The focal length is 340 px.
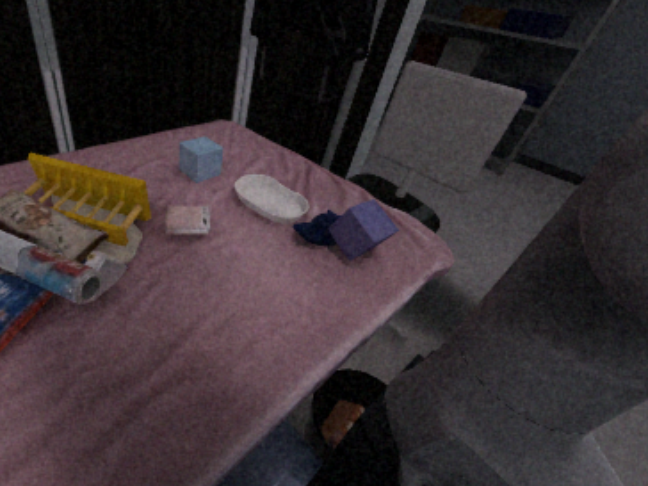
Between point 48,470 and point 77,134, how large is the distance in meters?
1.130

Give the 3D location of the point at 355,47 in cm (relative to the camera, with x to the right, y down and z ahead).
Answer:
(2.1, -18.6, 32.3)

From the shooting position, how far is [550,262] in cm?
32.0

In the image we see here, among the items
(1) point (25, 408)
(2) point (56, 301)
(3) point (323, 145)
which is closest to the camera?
(1) point (25, 408)

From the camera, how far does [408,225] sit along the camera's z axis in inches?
30.89

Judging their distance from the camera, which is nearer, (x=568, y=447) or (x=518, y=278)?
(x=518, y=278)

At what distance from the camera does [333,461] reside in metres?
0.507

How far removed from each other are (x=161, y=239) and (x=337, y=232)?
0.312 meters

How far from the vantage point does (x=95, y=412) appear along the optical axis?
319 mm

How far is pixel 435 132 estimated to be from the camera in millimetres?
1318

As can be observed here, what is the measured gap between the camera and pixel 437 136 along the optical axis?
51.98 inches

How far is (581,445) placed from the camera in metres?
0.359

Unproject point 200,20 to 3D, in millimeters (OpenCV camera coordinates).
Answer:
(-400, -708, 950)

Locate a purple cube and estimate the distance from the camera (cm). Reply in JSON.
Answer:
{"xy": [364, 234], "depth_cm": 59.5}

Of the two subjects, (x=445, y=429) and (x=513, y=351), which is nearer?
(x=513, y=351)

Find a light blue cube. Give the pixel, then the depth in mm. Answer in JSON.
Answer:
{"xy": [193, 155], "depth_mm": 654}

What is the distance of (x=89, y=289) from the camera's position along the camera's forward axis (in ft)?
1.263

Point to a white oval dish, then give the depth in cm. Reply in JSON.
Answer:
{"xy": [282, 200], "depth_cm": 71.9}

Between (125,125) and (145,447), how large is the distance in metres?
1.108

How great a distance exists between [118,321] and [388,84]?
164.6cm

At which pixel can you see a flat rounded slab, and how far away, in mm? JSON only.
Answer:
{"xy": [118, 251], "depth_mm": 473}

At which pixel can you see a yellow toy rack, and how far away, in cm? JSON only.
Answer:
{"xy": [66, 187], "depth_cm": 50.0}
